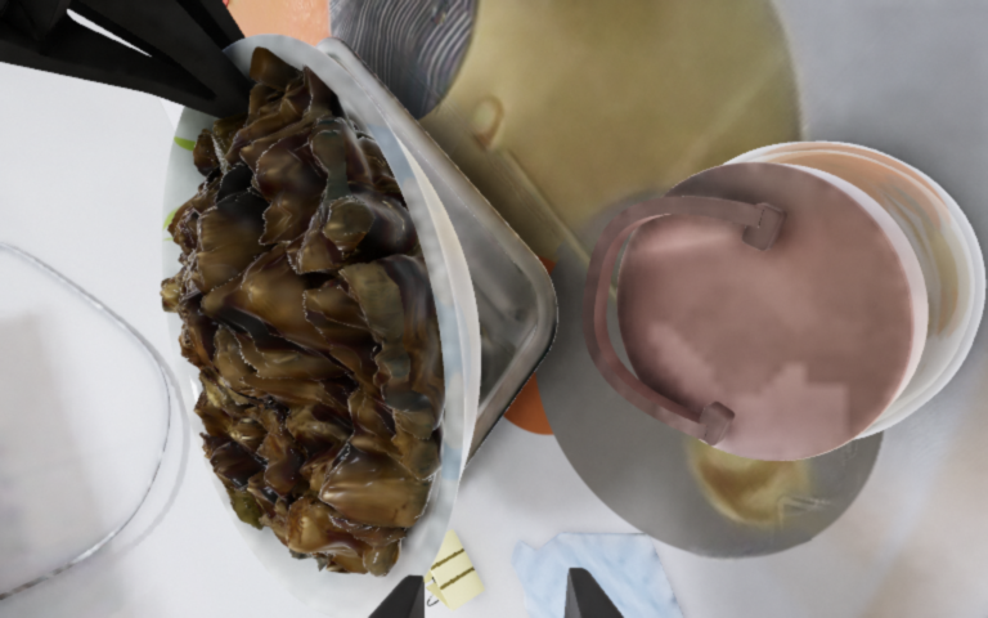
Is the gripper pointing at the point at (703, 377) tightly enough, meaning within 2 in? Write 1 for yes and 0 for no.
0
gripper to the point at (862, 542): go left or go right?
right
Looking down the gripper's axis, how far ahead of the tips is the point at (862, 542)?
approx. 6.0 in
Where's the point at (926, 462) relative to the claw, left or right?
right
From the tips of the fingers, how far forward along the approach axis is the point at (703, 377)?
approx. 4.2 in
